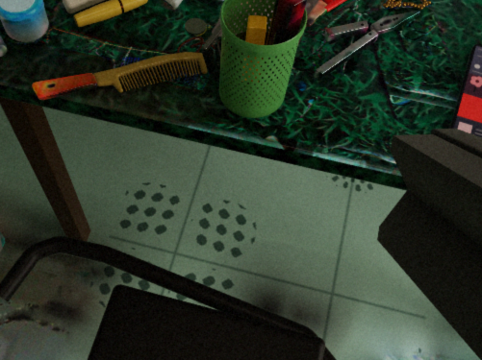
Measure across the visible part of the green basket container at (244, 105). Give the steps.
True span ~ 7.3 cm
Opposite edges: (221, 50), (296, 51)
Span in pixels = sqrt((296 - 221)**2 + (51 - 50)**2) = 75 px
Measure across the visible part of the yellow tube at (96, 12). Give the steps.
True span ~ 5.8 cm
Opposite edges: (75, 20), (120, 5)
Span in pixels = sqrt((120 - 75)**2 + (20 - 5)**2) = 47 px
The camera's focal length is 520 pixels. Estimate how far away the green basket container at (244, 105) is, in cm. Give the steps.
Distance = focal length * true span / span in pixels = 520 * 7.3 / 75 = 50.6 cm
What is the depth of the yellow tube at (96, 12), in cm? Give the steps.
Distance = focal length * true span / span in pixels = 520 * 5.8 / 47 = 64.2 cm
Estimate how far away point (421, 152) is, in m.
0.09
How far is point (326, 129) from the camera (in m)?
0.57
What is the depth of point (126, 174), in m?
1.42
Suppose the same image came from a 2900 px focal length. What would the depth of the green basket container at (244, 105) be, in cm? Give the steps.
Distance = focal length * true span / span in pixels = 2900 * 7.3 / 75 = 282.3 cm
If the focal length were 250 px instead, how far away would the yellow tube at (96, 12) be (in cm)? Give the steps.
Distance = focal length * true span / span in pixels = 250 * 5.8 / 47 = 30.9 cm
